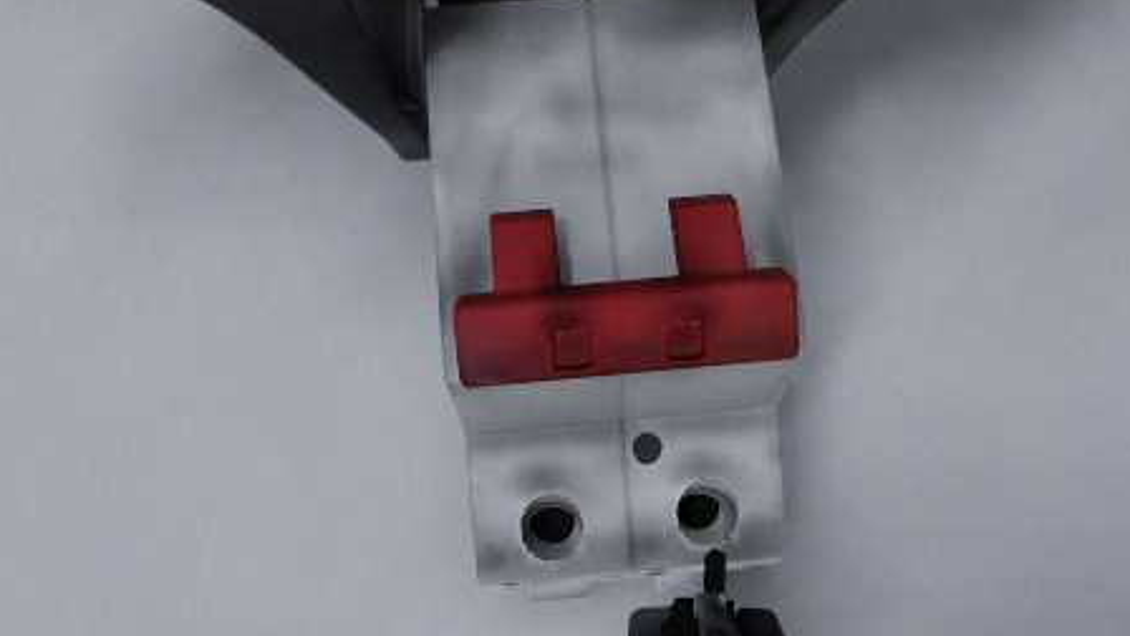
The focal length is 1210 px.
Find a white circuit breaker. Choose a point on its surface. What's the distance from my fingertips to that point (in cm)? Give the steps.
Where the fingertips would meet: at (675, 634), depth ≈ 11.2 cm
White circuit breaker: at (634, 468), depth ≈ 13.1 cm
Forward = object depth − fingertip depth = 13.1 − 11.2 = 1.9 cm
Right of the fingertips ≈ -0.3 cm
Down from the fingertips ≈ -1.2 cm
Straight-line distance = √(forward² + right² + down²) = √(1.9² + (-0.3)² + (-1.2)²) = 2.3 cm
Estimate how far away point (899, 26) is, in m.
0.196
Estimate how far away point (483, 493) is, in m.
0.131
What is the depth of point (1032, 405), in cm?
17.6
